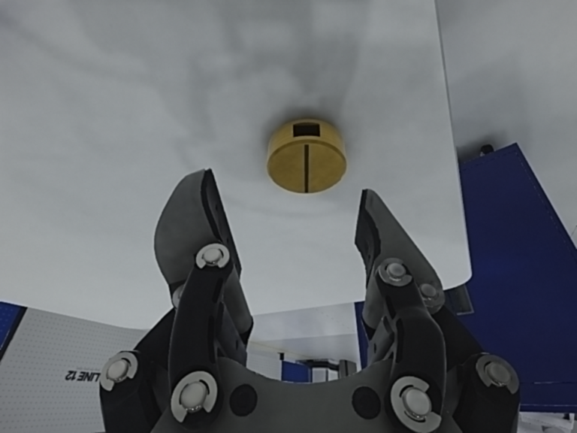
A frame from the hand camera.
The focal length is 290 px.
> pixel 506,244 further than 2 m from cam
Nope.
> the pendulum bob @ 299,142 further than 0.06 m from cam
Yep.
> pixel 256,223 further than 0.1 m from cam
Yep.
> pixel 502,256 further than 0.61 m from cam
Yep.
